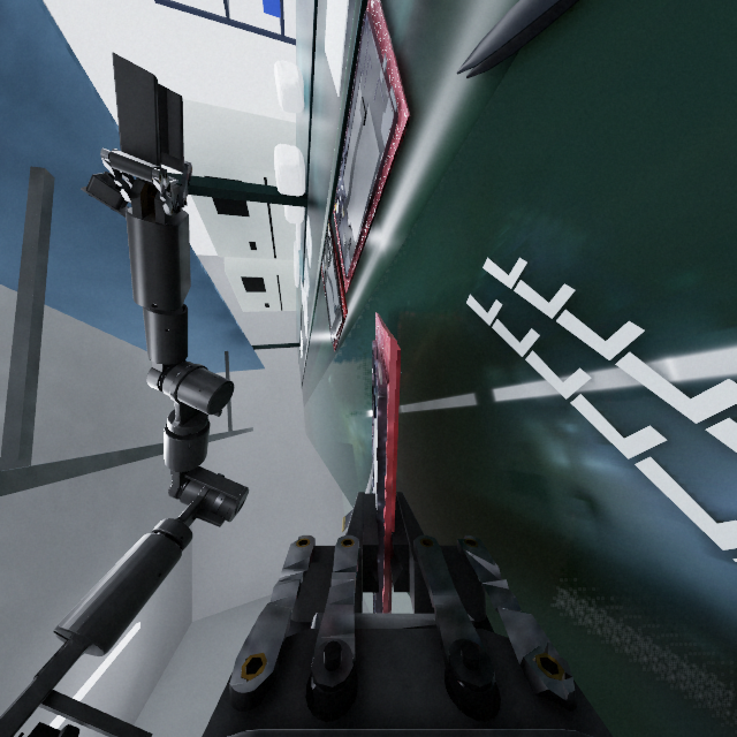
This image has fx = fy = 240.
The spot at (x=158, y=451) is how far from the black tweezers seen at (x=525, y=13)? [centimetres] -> around 146.6 cm
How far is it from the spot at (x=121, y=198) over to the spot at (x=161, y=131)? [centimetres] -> around 8.7 cm
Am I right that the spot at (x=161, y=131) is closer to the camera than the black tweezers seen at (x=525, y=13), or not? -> no
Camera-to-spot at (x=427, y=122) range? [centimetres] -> around 19.2 cm
